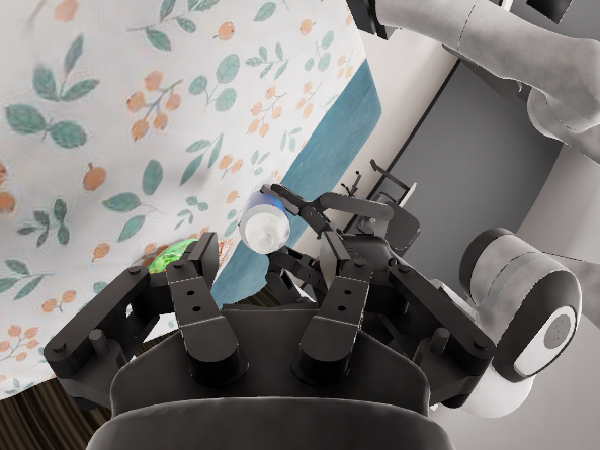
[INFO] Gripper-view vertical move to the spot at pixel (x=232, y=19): up
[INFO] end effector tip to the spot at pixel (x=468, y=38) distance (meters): 0.419
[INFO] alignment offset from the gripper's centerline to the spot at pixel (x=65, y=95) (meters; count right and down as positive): [-0.152, -0.106]
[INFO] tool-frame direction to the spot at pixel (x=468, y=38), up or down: up
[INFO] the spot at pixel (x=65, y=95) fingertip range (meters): 0.190
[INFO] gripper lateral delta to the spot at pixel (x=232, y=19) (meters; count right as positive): -0.035
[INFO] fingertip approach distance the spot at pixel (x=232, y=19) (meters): 0.137
